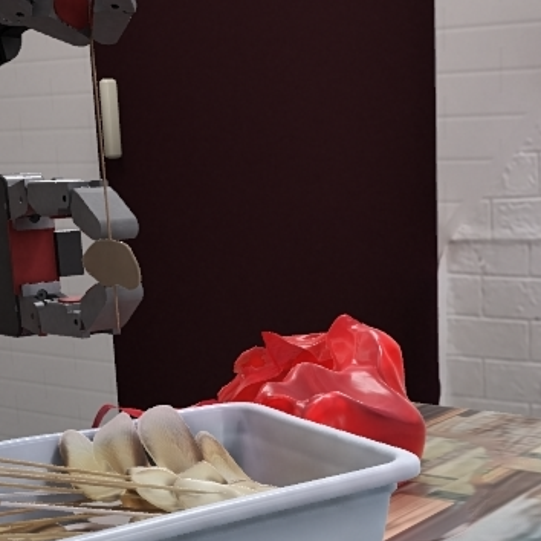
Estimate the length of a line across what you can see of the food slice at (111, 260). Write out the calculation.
Real size ≈ 3.7 cm
Opposite edges: (111, 240), (111, 286)
Size in pixels = 286 - 240 = 46 px
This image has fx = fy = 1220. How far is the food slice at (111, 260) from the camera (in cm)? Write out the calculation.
Depth = focal length × real size / size in pixels = 1220 × 3.7 / 46 = 98.1 cm
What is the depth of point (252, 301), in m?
2.629
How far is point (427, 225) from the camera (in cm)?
234.9
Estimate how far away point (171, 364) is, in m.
2.803
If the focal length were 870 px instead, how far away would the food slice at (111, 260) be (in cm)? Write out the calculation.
Depth = focal length × real size / size in pixels = 870 × 3.7 / 46 = 70.0 cm
